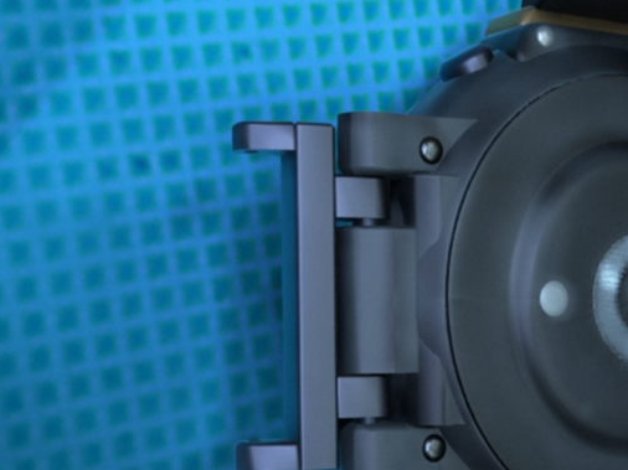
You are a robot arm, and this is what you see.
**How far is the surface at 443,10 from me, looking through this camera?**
14.6cm.

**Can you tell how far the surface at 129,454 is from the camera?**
12.6cm.

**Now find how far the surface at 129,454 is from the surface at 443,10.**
5.6cm.

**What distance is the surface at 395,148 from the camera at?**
11.0cm.

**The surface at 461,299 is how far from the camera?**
10.9cm.

